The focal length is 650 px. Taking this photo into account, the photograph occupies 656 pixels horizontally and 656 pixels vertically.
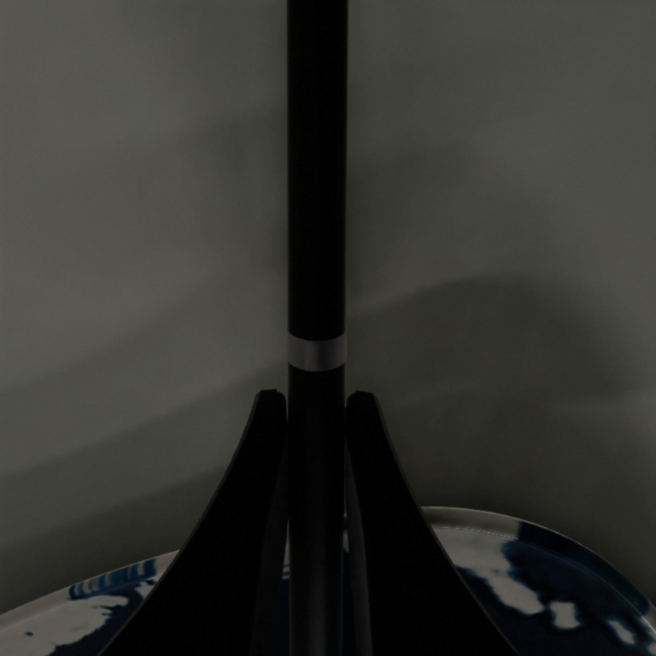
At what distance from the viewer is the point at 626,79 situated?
4.79 inches

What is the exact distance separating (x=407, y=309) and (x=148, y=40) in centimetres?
7.9

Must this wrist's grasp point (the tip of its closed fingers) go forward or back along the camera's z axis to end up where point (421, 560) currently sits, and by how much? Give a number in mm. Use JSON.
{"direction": "back", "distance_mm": 41}

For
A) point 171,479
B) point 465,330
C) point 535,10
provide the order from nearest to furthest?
point 535,10 → point 465,330 → point 171,479

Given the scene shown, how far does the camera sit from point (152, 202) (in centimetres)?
15.0

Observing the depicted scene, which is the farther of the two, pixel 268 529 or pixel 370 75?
pixel 370 75

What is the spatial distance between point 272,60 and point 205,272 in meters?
0.049

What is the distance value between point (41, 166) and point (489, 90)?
0.101 meters

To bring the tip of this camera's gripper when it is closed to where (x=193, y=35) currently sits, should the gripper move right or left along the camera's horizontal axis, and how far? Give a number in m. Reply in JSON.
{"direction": "left", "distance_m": 0.026}

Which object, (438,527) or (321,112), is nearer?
(321,112)

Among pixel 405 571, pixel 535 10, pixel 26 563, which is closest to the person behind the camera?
pixel 405 571

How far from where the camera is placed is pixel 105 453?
178mm

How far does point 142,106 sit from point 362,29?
0.165ft

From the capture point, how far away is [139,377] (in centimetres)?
16.7

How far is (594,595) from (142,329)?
11.8cm

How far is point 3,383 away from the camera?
0.580ft

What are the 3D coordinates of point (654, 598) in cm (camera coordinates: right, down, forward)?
(8.0, 6.6, 16.0)

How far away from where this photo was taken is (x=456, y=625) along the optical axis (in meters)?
0.082

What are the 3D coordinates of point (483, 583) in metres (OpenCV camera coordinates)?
(0.034, 0.056, 0.142)

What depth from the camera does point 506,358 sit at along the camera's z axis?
0.478 ft

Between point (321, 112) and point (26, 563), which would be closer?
point (321, 112)

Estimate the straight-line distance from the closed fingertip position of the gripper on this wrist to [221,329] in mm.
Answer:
40

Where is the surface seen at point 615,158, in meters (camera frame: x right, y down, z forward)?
(0.056, -0.033, 0.127)

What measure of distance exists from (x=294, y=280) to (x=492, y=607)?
0.302 ft

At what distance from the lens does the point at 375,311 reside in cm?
14.8

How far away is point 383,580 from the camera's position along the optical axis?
8.8 cm

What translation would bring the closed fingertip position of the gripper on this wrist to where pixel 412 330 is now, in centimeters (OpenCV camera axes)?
(2.1, -1.8, 1.6)
